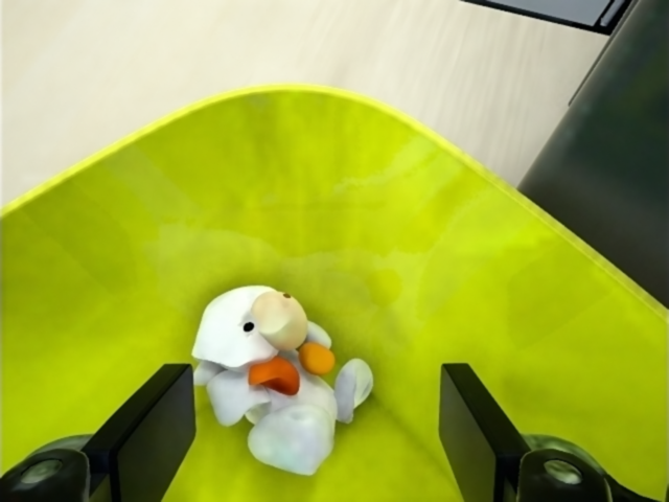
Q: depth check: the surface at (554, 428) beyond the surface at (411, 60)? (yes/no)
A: No.
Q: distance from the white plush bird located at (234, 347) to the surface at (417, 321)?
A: 5.7 cm.
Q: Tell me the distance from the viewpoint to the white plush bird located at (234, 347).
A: 10.9 cm.
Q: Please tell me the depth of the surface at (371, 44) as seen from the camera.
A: 21.7 cm.
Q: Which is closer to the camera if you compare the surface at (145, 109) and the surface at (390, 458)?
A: The surface at (390, 458).
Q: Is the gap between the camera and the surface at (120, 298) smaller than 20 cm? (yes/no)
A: Yes.
